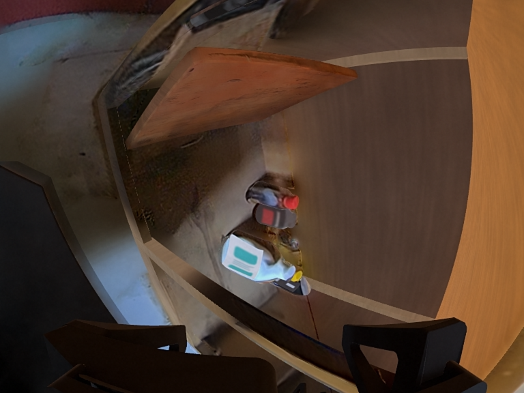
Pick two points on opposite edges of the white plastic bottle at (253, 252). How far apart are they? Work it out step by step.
Real size ≈ 11.6 cm
Edges: (244, 277), (260, 238)
Size in pixels = √((260 − 244)² + (277 − 238)²) = 42 px
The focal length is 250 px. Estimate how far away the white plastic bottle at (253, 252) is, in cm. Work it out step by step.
Depth = focal length × real size / size in pixels = 250 × 11.6 / 42 = 69.0 cm
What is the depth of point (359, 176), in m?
0.566
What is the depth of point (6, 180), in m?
0.196
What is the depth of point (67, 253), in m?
0.270
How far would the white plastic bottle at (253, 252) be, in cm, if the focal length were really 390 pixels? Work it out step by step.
Depth = focal length × real size / size in pixels = 390 × 11.6 / 42 = 107.7 cm
